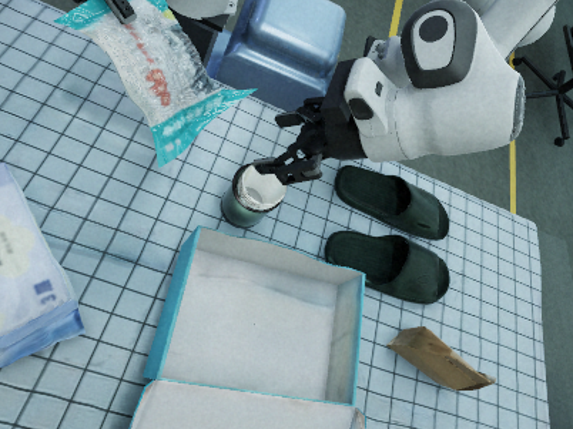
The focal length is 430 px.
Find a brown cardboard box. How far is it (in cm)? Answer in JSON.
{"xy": [428, 357], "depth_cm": 70.7}
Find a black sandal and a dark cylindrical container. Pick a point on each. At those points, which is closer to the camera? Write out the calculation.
Black sandal: at (414, 272), depth ≈ 79.6 cm
Dark cylindrical container: at (231, 214), depth ≈ 71.6 cm
Depths: 71.6 < 79.6
Closer to the camera: dark cylindrical container
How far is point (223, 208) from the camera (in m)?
0.736
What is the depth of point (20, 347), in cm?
52.1
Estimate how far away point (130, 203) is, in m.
0.691
